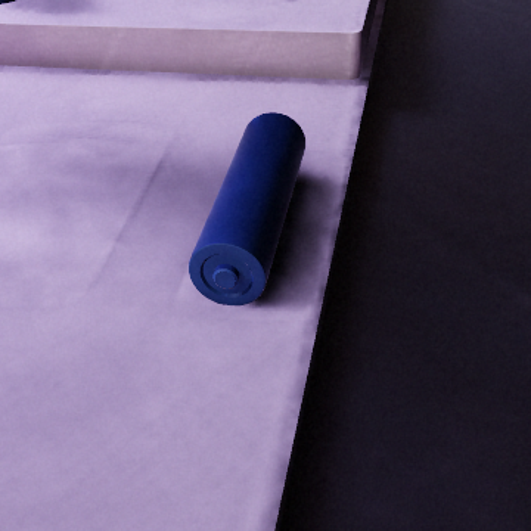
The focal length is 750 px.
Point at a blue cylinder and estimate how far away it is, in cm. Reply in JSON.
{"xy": [242, 254], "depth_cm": 13.1}
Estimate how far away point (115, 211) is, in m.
0.167
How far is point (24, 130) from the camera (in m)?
0.201
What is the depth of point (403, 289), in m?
0.150
